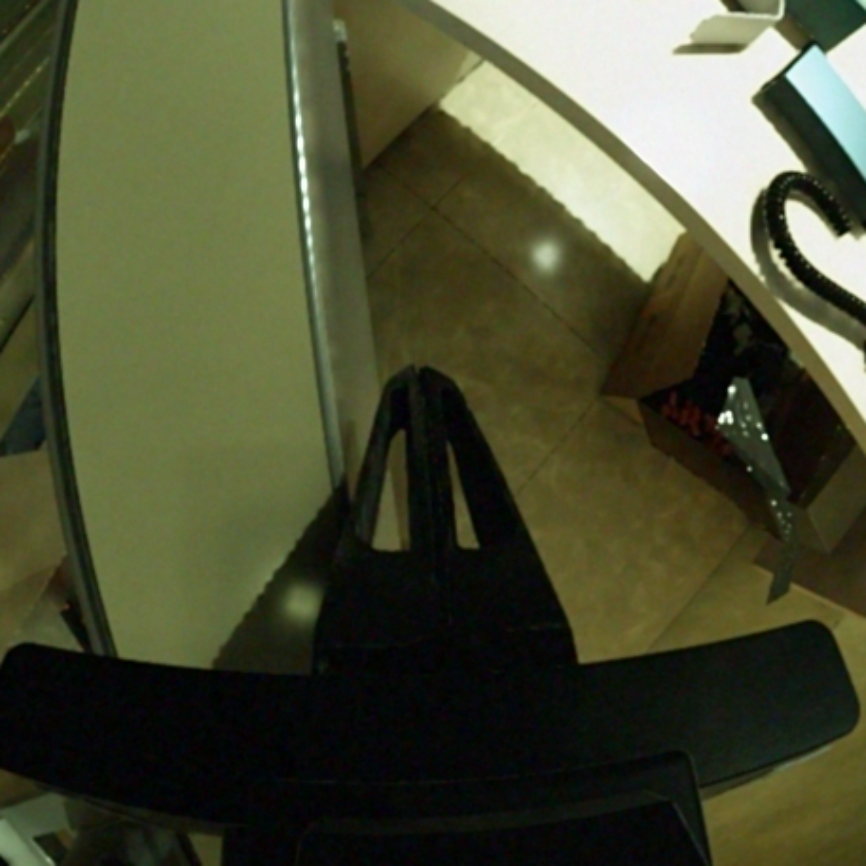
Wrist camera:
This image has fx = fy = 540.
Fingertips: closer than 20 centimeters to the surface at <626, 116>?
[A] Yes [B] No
[B]

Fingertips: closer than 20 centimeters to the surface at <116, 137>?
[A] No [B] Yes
[B]

